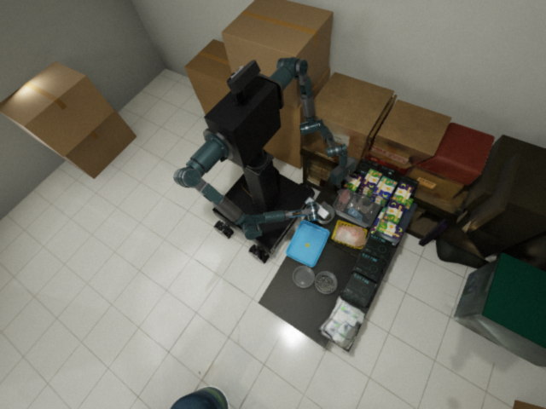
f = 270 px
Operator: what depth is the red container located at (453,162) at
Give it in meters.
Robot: ~1.44 metres.
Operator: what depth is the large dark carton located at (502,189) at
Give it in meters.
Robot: ~1.37 metres.
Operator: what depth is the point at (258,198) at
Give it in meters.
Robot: ~1.86 metres.
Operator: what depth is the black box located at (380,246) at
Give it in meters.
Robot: ~1.46 metres.
